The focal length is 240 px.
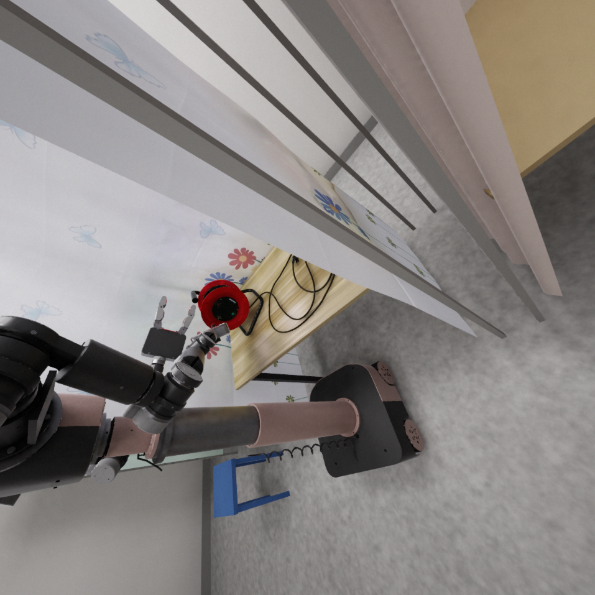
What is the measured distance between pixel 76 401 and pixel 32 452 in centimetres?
13.3

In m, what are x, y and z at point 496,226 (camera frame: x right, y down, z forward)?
(0.597, -0.212, 0.732)

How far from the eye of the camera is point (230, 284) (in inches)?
51.20

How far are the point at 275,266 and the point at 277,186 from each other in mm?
972

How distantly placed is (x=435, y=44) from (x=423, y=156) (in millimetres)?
100

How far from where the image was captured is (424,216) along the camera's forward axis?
1.495 metres

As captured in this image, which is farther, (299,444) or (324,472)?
(299,444)

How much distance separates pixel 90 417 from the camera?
55.0cm

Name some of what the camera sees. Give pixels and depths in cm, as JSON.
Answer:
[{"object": "red cable reel", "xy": [216, 306], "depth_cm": 116.2}, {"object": "black cable", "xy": [295, 259], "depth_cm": 108.9}]

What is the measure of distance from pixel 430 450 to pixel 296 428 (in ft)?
2.326

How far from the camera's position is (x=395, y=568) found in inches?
44.63

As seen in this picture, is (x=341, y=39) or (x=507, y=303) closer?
(x=341, y=39)

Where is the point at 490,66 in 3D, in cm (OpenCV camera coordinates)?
(51.5, -61.7, 65.9)

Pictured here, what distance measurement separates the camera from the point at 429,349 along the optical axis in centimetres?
127.6

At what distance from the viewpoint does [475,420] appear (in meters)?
1.059

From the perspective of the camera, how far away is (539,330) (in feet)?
3.232

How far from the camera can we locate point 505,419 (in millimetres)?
989

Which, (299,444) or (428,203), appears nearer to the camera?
(428,203)
